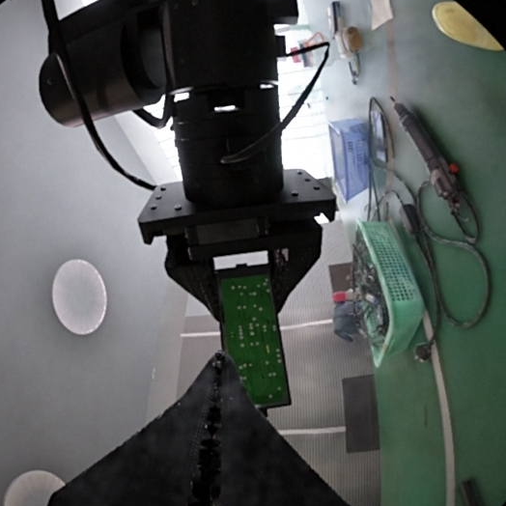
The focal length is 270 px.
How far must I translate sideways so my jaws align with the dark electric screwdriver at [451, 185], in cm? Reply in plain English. For the dark electric screwdriver at [451, 185]: 31.9 centimetres to the right.
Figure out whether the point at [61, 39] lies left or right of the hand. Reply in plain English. left
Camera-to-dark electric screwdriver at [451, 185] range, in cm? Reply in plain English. Looks like 30.8 centimetres.
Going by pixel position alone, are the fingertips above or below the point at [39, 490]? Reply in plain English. In the picture, the fingertips are above the point at [39, 490].
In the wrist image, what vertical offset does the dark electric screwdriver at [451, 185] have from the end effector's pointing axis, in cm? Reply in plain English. Offset is 6.0 centimetres up.
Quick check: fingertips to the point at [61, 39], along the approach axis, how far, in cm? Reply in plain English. It's 2.0 centimetres.
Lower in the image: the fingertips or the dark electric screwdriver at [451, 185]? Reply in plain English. The fingertips are lower in the image.
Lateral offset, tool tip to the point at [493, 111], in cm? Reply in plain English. About 30.3 centimetres to the right.
